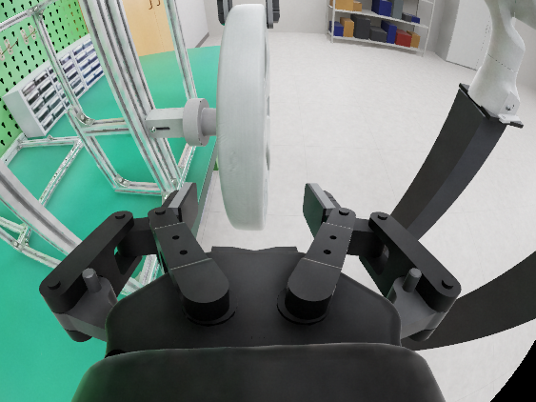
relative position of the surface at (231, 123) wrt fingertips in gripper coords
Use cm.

left 1.4 centimeters / up 4.1 centimeters / forward 3.7 centimeters

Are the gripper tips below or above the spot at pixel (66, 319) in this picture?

above

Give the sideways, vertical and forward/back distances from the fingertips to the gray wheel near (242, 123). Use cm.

left 0.6 centimeters / up 4.1 centimeters / forward 3.6 centimeters

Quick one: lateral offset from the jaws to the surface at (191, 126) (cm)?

left 7.2 centimeters

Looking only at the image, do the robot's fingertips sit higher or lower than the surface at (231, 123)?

lower

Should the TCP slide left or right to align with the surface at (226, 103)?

left

